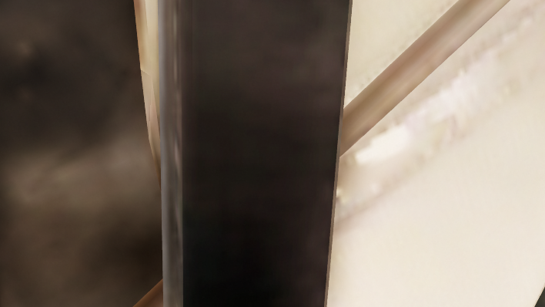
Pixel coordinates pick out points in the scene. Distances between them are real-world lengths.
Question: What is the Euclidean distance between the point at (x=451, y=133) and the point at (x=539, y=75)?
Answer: around 2.1 centimetres

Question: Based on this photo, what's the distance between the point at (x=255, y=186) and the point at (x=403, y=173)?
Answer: around 4.3 centimetres

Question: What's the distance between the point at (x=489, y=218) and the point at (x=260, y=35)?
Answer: around 7.1 centimetres

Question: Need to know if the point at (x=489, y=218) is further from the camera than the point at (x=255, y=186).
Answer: yes

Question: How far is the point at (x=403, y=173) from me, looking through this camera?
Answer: around 9.9 centimetres

